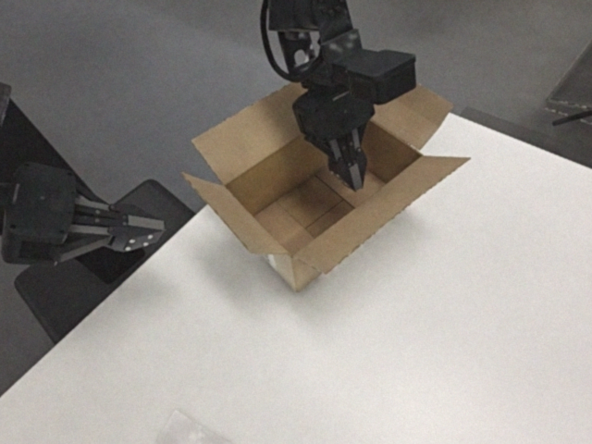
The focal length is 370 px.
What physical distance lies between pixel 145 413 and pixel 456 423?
1.130 feet

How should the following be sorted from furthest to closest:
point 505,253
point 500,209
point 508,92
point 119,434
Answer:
point 508,92 → point 500,209 → point 505,253 → point 119,434

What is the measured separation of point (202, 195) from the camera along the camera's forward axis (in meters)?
0.38

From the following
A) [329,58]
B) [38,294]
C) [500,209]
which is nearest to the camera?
[329,58]

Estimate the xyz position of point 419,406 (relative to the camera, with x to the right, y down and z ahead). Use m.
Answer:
(0.135, 0.202, 0.405)

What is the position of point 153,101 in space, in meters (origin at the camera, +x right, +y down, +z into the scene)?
(-0.788, -0.666, 2.039)

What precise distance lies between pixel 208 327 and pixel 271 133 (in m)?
0.27

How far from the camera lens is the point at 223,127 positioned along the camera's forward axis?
477 millimetres

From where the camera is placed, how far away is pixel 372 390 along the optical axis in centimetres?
41.8

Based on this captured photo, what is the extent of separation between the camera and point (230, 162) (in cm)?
47.2

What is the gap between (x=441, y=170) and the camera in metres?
0.41

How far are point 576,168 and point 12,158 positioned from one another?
1.01m

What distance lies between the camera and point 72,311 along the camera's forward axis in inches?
43.53

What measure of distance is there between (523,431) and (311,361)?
23.1cm

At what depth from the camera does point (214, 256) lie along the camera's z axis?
0.53 m

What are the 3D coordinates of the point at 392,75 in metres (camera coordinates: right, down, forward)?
(0.081, -0.122, 0.309)

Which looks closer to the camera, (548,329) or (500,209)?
(548,329)

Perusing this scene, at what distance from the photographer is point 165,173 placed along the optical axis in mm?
1728

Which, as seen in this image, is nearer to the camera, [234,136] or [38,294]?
[234,136]

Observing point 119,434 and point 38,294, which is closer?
point 119,434

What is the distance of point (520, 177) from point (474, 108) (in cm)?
142.7

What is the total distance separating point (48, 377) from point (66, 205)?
25.5 centimetres

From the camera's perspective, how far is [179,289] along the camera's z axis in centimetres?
50.4
